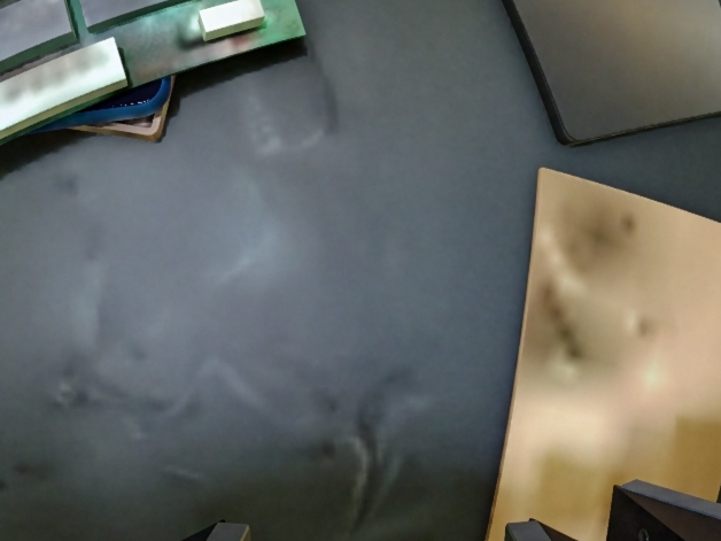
depth from camera for point 672,161
From where the picture was taken, point 672,161 is about 0.189 m away.

how far away is point 442,267 from point 535,8
Straight-line distance, point 535,8 to point 442,267: 0.100 m.

Find the depth of point 442,267.
In this image, the depth of point 442,267 is roughly 0.164 m.

What's the range from the camera to point 535,8?
Point 535,8 has a depth from the camera of 0.166 m.

Give the depth of point 218,450 relative to the camera.
The distance between the camera and point 218,450 comes out to 0.147 m.

From where the camera is, is point 471,214 the more distant one compared to point 80,184? True or false?
True.

